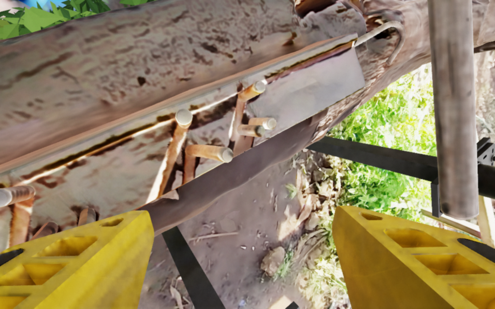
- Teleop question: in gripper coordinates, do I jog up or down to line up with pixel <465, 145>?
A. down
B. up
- A
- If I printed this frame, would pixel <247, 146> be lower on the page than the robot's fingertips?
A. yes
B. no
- B
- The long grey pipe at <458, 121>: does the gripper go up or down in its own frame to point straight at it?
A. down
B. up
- A
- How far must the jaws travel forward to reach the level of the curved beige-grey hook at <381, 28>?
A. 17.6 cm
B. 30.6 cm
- B
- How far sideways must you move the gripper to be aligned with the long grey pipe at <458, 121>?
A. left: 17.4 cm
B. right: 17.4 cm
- B
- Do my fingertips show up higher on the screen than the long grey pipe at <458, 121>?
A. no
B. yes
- A
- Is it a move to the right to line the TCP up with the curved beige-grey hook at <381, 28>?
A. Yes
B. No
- A
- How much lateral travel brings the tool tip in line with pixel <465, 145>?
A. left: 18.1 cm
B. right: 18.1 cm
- B
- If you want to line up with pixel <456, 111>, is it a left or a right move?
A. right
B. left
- A
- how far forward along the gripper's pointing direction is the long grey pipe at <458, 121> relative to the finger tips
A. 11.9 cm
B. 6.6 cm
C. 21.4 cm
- A
